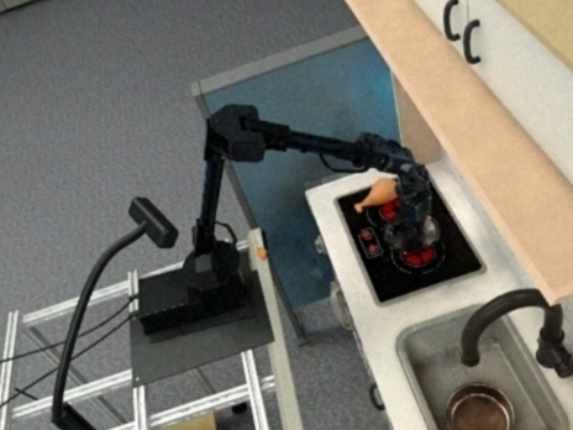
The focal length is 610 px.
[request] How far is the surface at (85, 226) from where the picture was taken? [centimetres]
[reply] Estimated at 235.0 cm.
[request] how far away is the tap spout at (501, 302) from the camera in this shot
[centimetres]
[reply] That's 77.8 cm.
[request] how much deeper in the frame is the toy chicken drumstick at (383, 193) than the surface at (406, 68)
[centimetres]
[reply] Looks like 41.3 cm.
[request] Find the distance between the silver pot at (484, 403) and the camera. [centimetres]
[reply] Around 95.4 cm.
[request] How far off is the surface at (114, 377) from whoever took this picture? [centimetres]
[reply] It's roughly 109.6 cm from the lens.
